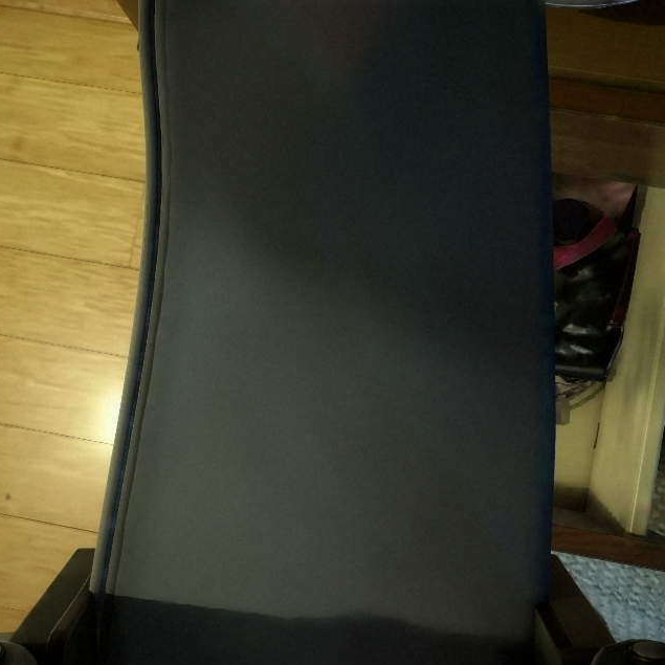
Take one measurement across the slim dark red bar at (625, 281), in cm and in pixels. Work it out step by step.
Real span: about 7.1 cm
Edges: (613, 326), (639, 232)
Span in the image = sqrt((639 - 613)^2 + (326 - 232)^2) = 98 px
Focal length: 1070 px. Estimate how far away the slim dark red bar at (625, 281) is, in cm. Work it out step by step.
Distance = focal length * real span / span in the image = 1070 * 7.1 / 98 = 77.5 cm
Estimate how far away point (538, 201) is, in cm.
13.8
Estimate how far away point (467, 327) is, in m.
0.134
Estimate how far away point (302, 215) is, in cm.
13.2
